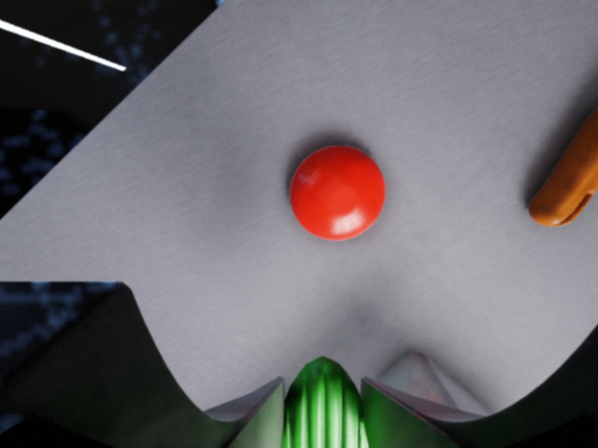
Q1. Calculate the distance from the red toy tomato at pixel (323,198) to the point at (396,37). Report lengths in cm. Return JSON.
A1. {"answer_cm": 8.7}

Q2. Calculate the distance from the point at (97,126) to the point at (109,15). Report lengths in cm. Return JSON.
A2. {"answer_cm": 58.5}

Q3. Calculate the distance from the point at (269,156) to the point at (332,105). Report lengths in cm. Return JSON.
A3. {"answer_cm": 4.2}

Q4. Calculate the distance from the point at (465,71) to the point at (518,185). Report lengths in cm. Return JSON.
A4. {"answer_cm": 7.5}

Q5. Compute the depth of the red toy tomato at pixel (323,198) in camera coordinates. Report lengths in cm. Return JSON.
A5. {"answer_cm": 15.3}

